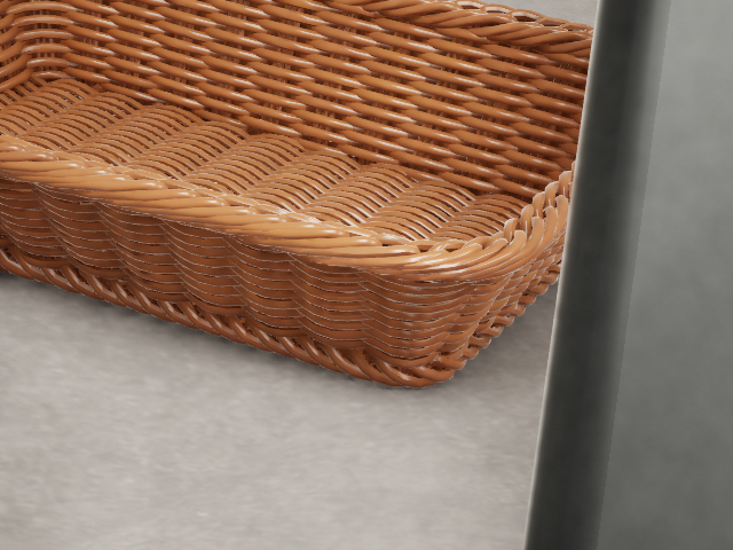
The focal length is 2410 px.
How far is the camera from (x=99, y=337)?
0.75 metres

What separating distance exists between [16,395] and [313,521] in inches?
4.26

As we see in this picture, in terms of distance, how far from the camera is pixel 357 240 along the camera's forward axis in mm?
678

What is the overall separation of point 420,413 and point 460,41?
179 mm

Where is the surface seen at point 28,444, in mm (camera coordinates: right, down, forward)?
(-97, 49, 693)

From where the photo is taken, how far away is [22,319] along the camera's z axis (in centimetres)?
76.0

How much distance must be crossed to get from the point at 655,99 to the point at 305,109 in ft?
1.74

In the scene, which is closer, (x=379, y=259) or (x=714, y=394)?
(x=714, y=394)

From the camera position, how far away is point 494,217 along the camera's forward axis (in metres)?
0.82

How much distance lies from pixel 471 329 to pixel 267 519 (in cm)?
10.3

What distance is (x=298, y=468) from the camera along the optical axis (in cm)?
69.0

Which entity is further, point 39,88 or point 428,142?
point 39,88

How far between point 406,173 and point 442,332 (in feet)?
0.47

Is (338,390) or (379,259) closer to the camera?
(379,259)

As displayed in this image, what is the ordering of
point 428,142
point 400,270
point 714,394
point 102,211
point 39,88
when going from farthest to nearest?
point 39,88
point 428,142
point 102,211
point 400,270
point 714,394

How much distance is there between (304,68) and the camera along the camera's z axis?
87.3 centimetres

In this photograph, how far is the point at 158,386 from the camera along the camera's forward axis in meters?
0.73

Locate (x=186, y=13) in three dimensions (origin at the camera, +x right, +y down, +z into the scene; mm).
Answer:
(-67, -97, 891)

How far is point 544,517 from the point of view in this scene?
0.35m

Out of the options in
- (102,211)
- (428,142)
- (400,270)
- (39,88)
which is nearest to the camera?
(400,270)

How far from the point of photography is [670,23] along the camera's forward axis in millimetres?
349

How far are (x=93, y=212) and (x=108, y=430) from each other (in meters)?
0.07

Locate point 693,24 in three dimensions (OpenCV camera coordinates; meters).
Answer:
(0.047, -0.036, 0.348)
